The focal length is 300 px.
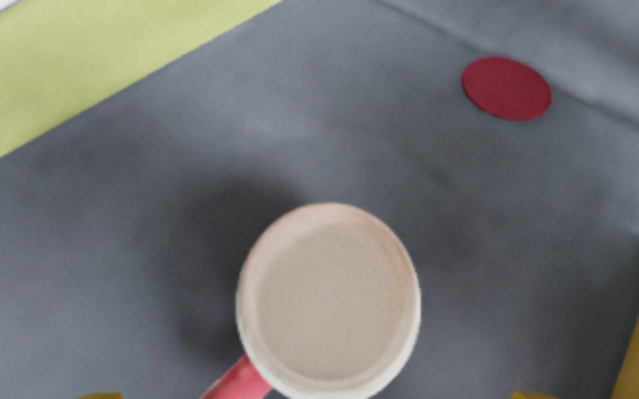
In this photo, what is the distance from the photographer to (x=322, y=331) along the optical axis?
207mm

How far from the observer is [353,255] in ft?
0.721

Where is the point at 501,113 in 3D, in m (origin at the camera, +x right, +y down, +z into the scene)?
(0.181, -0.088, 0.279)

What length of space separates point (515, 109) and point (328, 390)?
0.298m

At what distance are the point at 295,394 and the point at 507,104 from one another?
1.005 ft

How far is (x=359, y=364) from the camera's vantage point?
19.1 cm

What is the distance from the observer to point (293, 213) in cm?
14.6

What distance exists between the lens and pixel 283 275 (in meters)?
0.217

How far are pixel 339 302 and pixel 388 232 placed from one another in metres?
0.093

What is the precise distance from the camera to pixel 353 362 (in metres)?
0.194

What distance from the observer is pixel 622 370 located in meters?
0.201

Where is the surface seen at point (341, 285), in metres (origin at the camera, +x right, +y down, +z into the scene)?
(0.017, 0.056, 0.218)

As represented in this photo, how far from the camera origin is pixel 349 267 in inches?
8.72

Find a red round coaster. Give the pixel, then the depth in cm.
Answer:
[501,84], 29.5 cm
